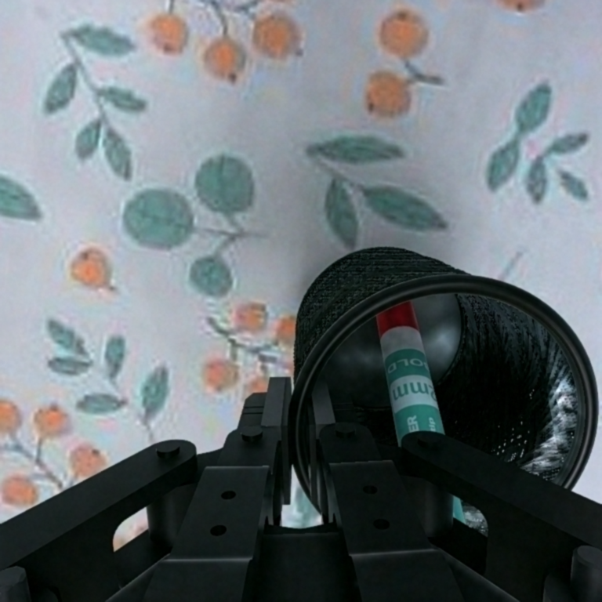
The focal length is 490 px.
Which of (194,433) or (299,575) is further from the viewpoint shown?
(194,433)

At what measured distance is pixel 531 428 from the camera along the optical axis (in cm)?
16.8

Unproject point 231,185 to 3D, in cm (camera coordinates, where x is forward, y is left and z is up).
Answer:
(25.5, 3.6, 6.0)

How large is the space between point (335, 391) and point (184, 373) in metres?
0.142

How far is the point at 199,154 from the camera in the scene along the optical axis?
0.252 m

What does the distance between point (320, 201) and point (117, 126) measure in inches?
4.32

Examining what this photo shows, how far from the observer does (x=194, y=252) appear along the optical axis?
260mm

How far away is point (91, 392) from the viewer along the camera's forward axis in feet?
0.894

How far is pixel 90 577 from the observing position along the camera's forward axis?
8.8 centimetres

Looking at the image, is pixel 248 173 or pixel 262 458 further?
pixel 248 173

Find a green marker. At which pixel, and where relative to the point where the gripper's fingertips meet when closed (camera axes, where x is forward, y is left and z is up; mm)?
(413, 400), offset (18, -40, 1)

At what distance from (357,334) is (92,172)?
0.158 meters

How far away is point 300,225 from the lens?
25.9cm

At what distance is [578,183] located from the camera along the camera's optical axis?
0.257 metres

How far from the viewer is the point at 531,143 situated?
25.3 centimetres

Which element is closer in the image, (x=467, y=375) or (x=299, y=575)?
(x=299, y=575)

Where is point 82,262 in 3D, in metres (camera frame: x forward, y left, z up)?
(0.260, 0.116, 0.020)

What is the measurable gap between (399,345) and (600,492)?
195mm
